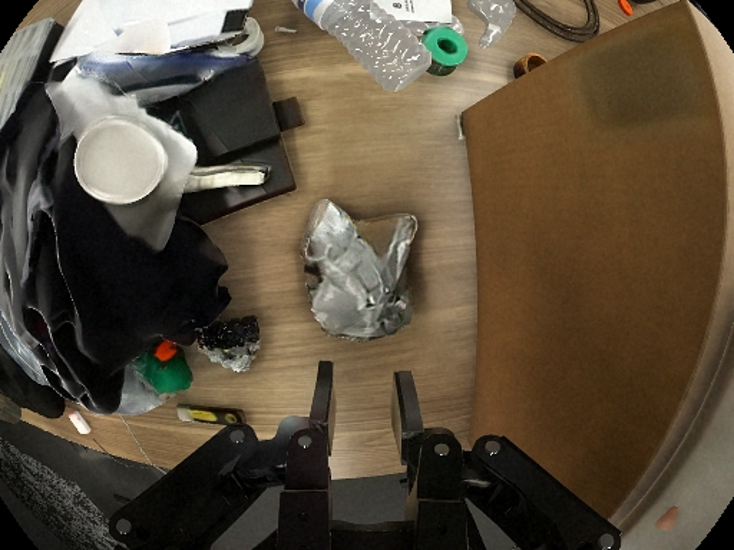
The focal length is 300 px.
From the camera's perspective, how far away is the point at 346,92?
0.259 m

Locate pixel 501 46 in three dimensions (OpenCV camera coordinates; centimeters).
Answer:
(16.0, -27.2, 25.2)

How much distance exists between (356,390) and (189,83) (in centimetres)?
38.9

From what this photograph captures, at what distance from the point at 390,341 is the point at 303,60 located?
325 millimetres

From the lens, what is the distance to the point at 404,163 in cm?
28.4

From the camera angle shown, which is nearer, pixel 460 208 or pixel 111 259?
pixel 111 259

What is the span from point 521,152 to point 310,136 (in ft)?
0.641

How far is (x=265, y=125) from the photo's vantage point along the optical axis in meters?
0.242

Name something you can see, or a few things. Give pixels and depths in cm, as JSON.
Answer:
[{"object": "crumpled bag", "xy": [349, 252], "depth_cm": 27.6}, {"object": "foil wrapper", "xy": [215, 343], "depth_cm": 27.6}, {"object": "white round disc", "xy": [125, 148], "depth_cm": 16.6}, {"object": "clear plastic water bottle", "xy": [364, 42], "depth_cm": 20.0}, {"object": "translucent grey blob", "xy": [493, 16], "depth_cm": 23.2}]

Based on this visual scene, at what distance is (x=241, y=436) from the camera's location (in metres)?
0.074

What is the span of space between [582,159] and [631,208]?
1.73 inches

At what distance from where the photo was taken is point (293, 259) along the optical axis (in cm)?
29.9

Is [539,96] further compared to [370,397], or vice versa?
[370,397]

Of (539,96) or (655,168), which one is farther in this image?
(539,96)

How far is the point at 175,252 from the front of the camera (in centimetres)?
23.5

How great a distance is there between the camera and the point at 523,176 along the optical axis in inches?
7.68

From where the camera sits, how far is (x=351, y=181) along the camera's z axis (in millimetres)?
284

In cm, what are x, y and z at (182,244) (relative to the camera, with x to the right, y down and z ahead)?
(-17.6, -2.9, 24.4)
